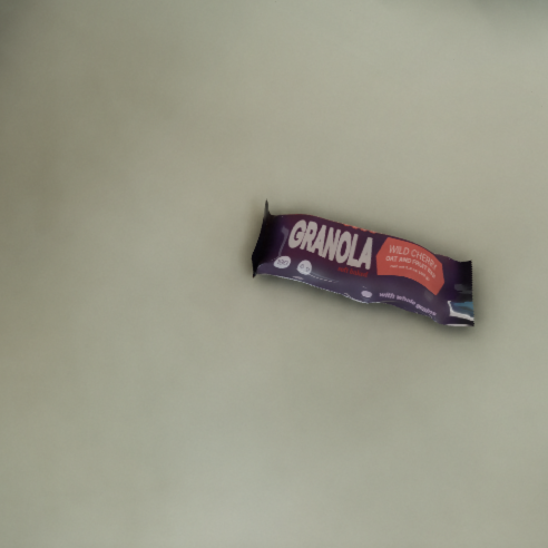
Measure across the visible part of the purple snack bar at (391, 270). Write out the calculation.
Physical size ≈ 13.6 cm
Opposite edges: (258, 238), (472, 291)
Size in the image = √((472 - 258)² + (291 - 238)²) = 220 px
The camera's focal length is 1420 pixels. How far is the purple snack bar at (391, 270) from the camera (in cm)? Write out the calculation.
Depth = focal length × physical size / size in the image = 1420 × 13.6 / 220 = 87.8 cm
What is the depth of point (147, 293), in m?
0.875
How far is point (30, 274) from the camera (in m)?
0.885
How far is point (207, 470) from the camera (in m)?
0.822
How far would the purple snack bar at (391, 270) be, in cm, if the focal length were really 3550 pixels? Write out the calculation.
Depth = focal length × physical size / size in the image = 3550 × 13.6 / 220 = 219.5 cm
